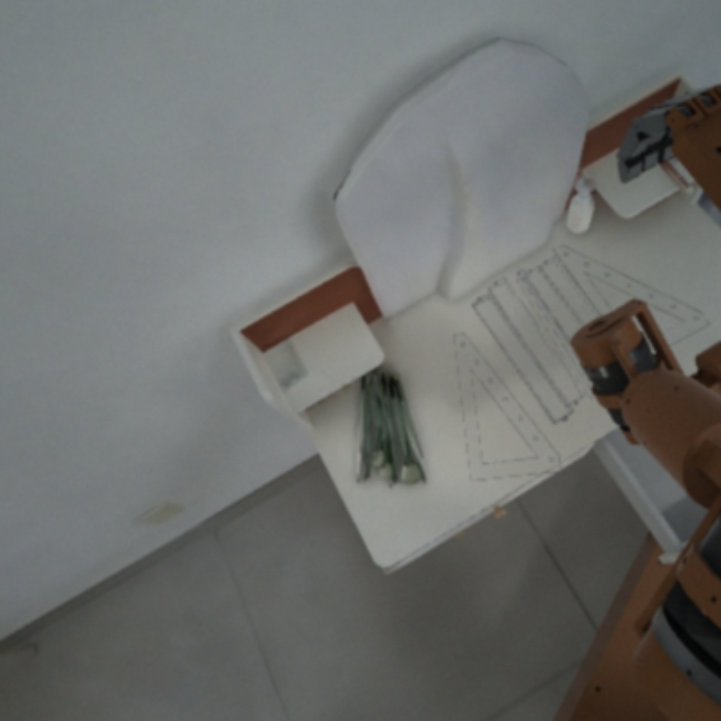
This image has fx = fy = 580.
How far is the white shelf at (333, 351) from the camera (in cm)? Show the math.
True size: about 16.7 cm
Edges: (278, 384), (370, 330)
Apparent size = sqrt((370 - 278)^2 + (384 - 330)^2) = 107 px
Depth = focal length * true size / apparent size = 580 * 16.7 / 107 = 90.5 cm
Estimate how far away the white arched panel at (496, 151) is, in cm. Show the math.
True size: about 38.7 cm
Edges: (349, 245), (588, 94)
Apparent size = sqrt((588 - 349)^2 + (245 - 94)^2) = 283 px
Depth = focal length * true size / apparent size = 580 * 38.7 / 283 = 79.3 cm
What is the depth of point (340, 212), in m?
0.73
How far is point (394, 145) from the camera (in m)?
0.68
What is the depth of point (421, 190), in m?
0.78
